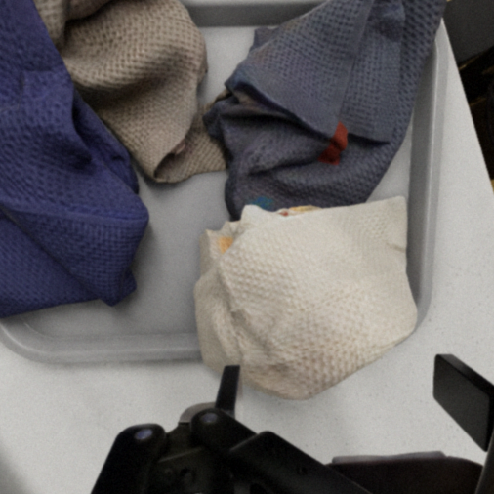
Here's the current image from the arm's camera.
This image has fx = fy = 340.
The cream cloth seen at (305, 275) measures 6.9 inches across.
The blue cloth seen at (28, 157) and the dark grey cloth seen at (298, 131) sit about 7.7 inches from each other.
The blue cloth seen at (28, 157) is at a depth of 9.6 inches.
